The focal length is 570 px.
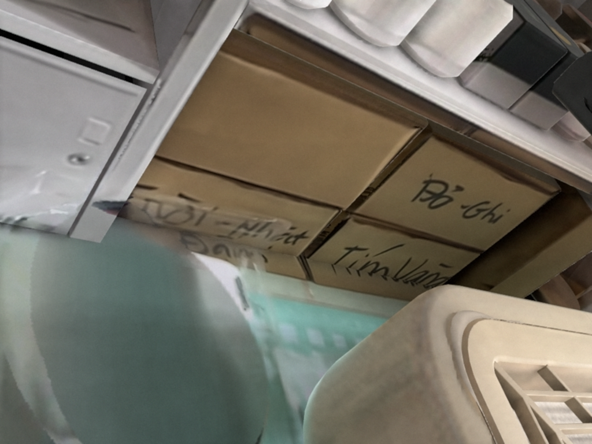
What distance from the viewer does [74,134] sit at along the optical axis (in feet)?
0.647

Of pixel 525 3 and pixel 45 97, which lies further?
pixel 525 3

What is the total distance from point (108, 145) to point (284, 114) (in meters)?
0.071

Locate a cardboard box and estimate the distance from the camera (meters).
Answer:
(226,216), 0.274 meters

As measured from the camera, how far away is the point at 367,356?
0.214m

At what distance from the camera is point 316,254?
31.7 cm

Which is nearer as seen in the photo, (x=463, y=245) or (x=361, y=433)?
(x=361, y=433)

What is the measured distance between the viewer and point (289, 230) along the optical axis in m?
0.295

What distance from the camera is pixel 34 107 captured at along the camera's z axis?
18.5 cm

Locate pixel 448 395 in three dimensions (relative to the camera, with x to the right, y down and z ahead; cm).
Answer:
(4.8, 5.5, 18.0)

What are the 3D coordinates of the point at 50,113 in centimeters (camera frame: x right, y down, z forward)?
(-8.1, -3.6, 18.8)

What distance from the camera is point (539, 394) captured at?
207 mm

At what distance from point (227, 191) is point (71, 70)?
0.318 ft

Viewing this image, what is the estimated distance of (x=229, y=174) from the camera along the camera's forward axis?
25.3 centimetres

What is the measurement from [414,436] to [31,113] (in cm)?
16.2

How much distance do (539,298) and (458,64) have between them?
20.2 cm

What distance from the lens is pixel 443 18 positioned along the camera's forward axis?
0.728 ft

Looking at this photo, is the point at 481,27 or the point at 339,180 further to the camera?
the point at 339,180
